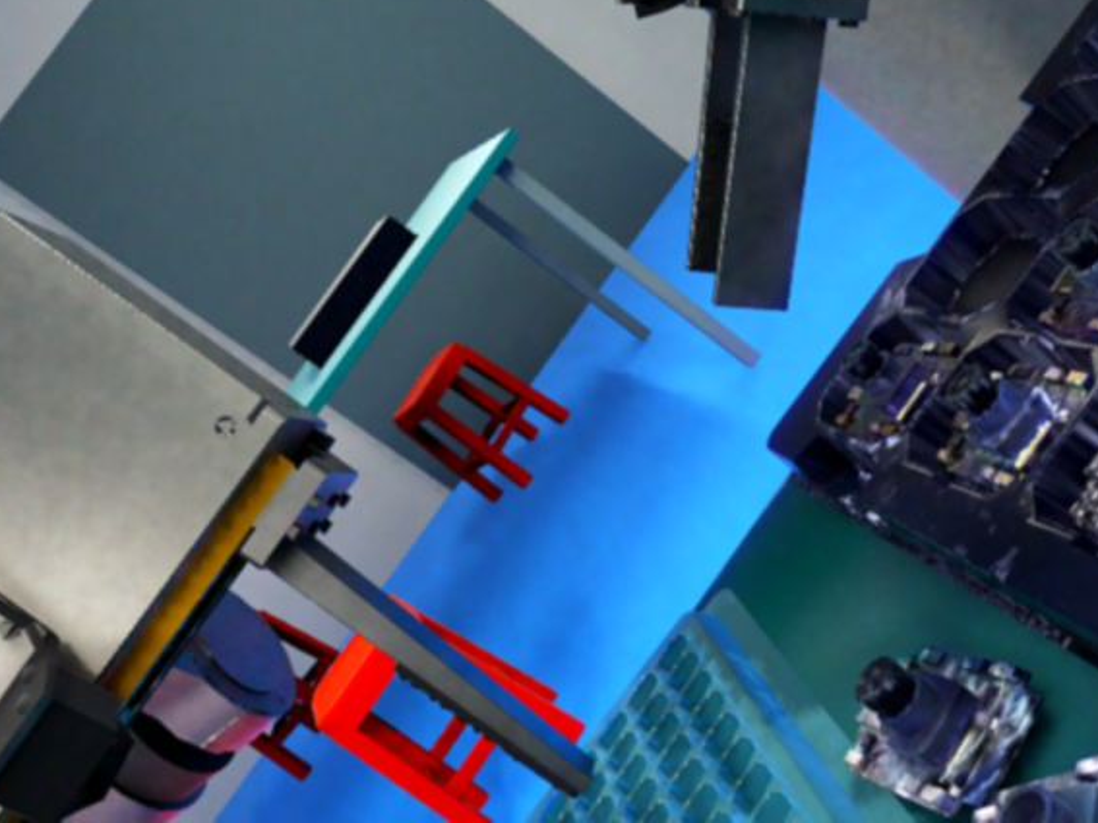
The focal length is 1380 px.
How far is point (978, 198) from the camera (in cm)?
51.0
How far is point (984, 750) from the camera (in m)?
0.33
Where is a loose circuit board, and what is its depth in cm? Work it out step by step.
Position in the image: (918, 738)
Edges: (902, 796), (967, 654)
Apparent span = √((967 - 902)² + (796 - 654)²) = 156 px
Physical span ≈ 4.0 cm
Distance = focal length · physical span / apparent span = 1380 · 4.0 / 156 = 35.4 cm
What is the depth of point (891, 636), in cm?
41.4
